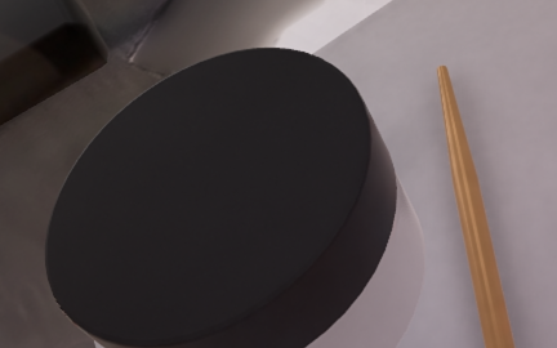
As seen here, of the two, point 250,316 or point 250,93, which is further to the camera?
point 250,93

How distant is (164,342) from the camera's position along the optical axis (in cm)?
14.5

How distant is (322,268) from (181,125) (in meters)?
0.060

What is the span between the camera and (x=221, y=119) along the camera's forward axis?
17.9 cm

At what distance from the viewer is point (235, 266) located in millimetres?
149

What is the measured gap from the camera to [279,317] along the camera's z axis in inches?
5.69

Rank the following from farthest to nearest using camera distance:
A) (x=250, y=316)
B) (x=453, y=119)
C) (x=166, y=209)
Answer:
(x=453, y=119)
(x=166, y=209)
(x=250, y=316)

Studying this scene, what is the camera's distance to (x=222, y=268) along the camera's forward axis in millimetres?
150

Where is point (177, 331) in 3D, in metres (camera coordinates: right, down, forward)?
(-0.020, 0.031, 0.145)

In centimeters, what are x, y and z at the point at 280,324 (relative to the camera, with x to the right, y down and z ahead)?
(0.0, 2.9, 14.6)

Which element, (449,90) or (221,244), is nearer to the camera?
(221,244)

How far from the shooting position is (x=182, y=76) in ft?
0.645

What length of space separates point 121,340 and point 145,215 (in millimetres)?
31

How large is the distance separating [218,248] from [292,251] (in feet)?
0.057

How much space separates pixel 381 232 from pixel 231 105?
50mm

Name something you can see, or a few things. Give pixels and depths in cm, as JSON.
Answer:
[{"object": "thin brown stick", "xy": [475, 235], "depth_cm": 18.2}]

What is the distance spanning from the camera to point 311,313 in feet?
0.487

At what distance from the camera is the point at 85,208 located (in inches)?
7.08
